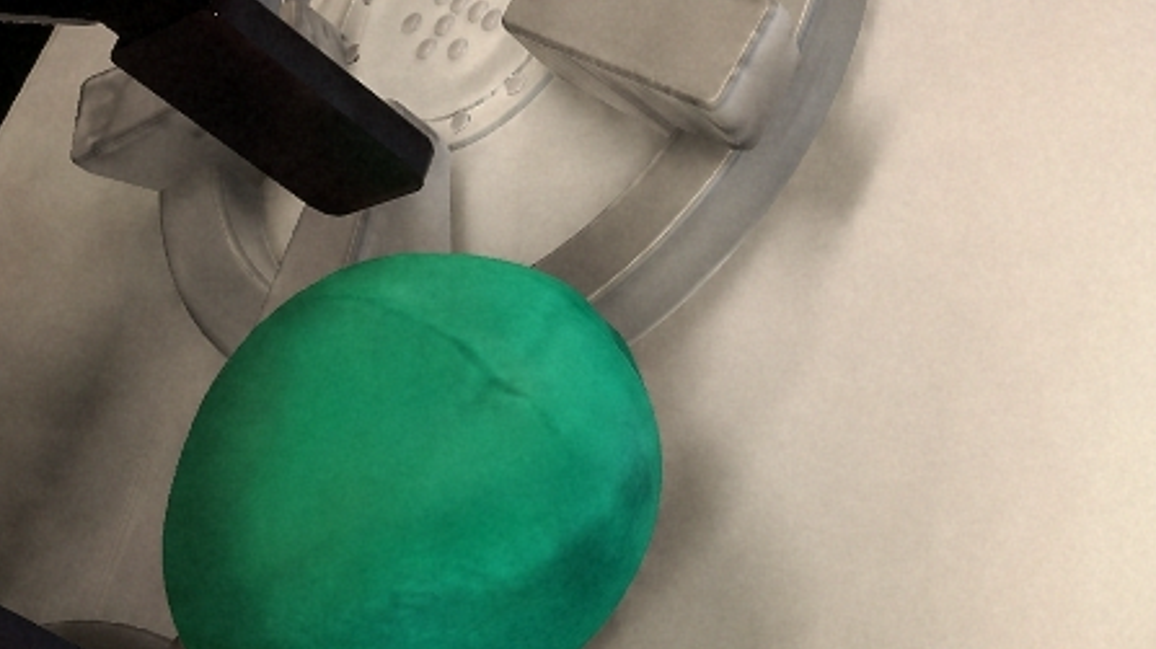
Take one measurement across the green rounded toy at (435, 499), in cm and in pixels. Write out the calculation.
Real size ≈ 6.0 cm
Edges: (165, 489), (661, 509)
Size in the image = √((661 - 165)² + (509 - 489)²) = 496 px
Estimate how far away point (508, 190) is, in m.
0.319
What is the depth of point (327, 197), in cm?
28.3
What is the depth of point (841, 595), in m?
0.268
